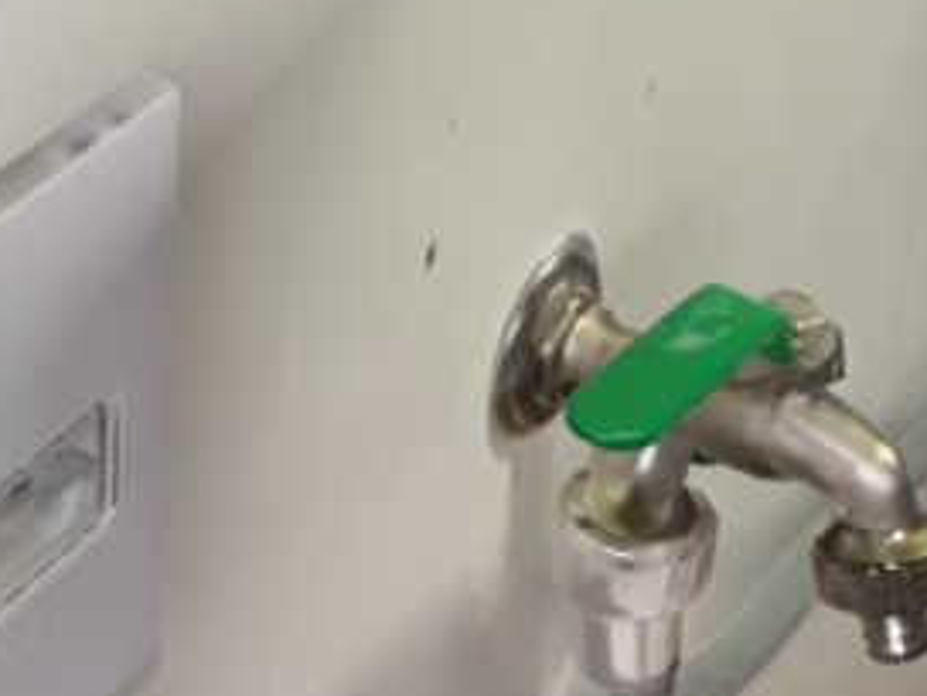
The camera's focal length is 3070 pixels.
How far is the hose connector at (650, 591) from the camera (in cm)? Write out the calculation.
True span: about 3.1 cm
Edges: (572, 611), (708, 577)
Span in the image = sqrt((708 - 572)^2 + (611 - 577)^2) = 140 px
Distance = focal length * true span / span in the image = 3070 * 3.1 / 140 = 68.0 cm
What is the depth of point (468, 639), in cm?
67.8
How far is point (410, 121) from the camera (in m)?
0.562
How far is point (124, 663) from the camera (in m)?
0.519
